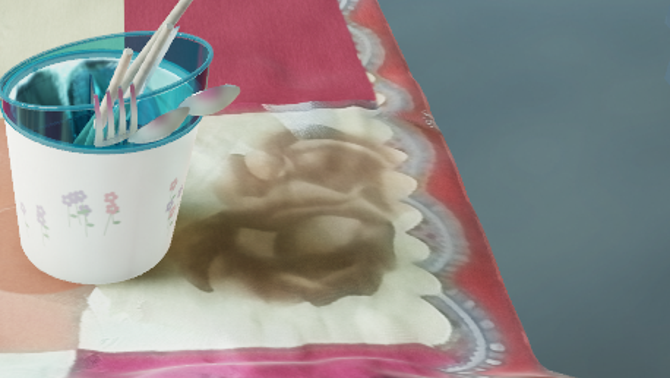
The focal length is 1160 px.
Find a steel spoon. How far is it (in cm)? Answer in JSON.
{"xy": [151, 131], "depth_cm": 64.2}
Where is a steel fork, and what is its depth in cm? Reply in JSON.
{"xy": [120, 136], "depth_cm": 63.5}
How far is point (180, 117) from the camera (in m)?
0.648
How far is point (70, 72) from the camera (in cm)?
76.2
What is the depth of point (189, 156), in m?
0.717
